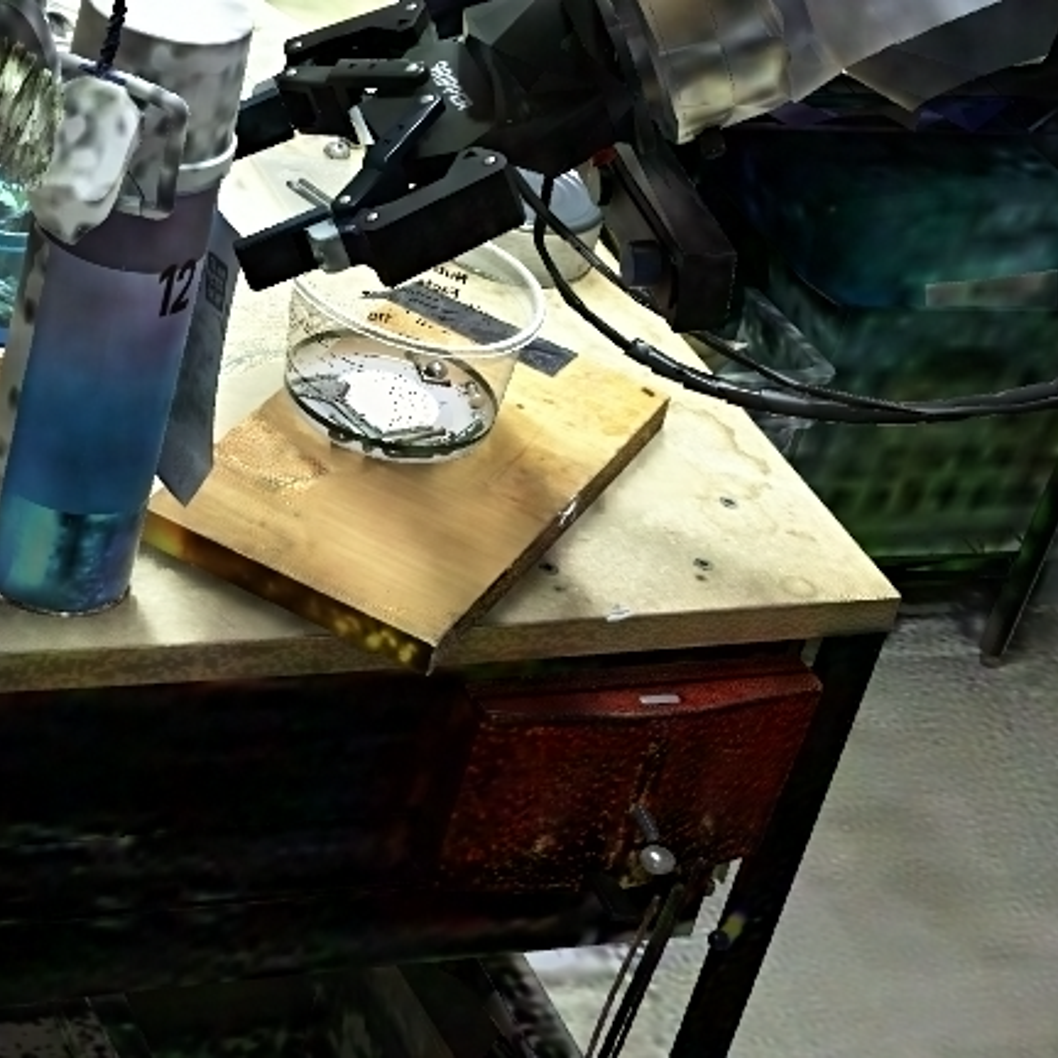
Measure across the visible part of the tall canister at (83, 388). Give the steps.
True size: about 8.5 cm
Endpoints: (0, 373), (215, 414)
Apparent size = sqrt((215 - 0)^2 + (414 - 373)^2) = 219 px
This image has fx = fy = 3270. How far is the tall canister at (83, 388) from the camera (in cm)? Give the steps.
Distance from the camera = focal length * true size / apparent size = 3270 * 8.5 / 219 = 126.9 cm
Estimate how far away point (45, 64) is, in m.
1.08
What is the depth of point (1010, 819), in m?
2.94
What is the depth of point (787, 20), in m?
1.20
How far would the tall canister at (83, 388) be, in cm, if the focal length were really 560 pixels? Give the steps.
Distance from the camera = focal length * true size / apparent size = 560 * 8.5 / 219 = 21.7 cm
